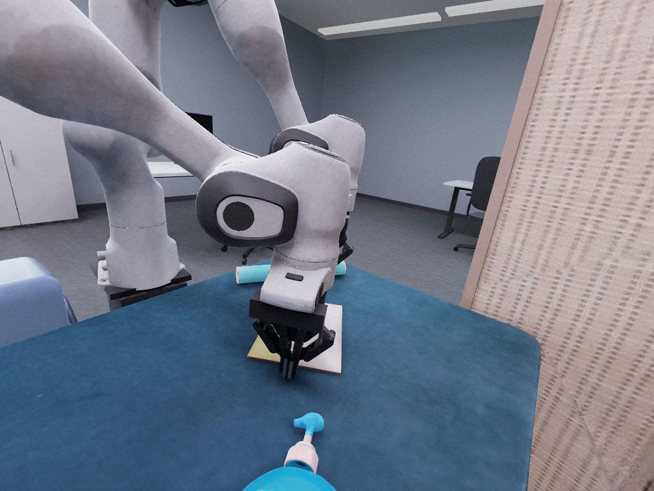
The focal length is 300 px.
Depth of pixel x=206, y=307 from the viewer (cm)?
64.3 centimetres.

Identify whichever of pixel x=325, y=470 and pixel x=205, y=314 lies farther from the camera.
Pixel x=205, y=314.

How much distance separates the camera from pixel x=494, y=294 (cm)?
73.9 centimetres.

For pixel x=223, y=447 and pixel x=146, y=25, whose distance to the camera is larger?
Pixel x=146, y=25.

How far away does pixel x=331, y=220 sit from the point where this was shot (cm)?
35.1 centimetres.

